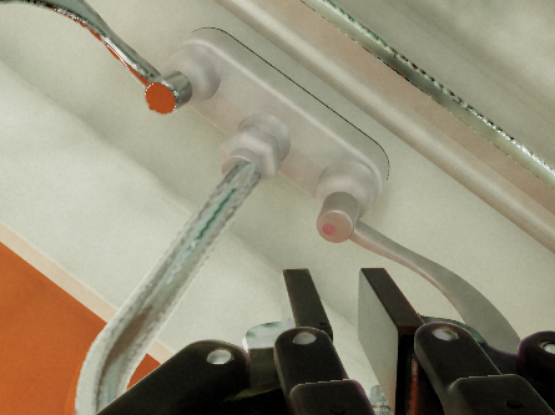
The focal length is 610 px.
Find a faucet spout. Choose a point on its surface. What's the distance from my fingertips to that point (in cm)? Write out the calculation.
Where the fingertips would meet: pixel (334, 302), depth: about 16.9 cm
Faucet spout: pixel (105, 376), depth: about 17.6 cm
Ahead = object depth - fingertip depth = 17.6 - 16.9 = 0.7 cm
Right of the fingertips: about -6.5 cm
Down from the fingertips: about 2.4 cm
Straight-line distance = sqrt(ahead^2 + right^2 + down^2) = sqrt(0.7^2 + (-6.5)^2 + 2.4^2) = 7.0 cm
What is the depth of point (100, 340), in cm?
18.8
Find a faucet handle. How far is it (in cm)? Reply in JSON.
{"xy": [167, 89], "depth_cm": 28.4}
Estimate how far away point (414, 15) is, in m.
0.367
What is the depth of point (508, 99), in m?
0.350
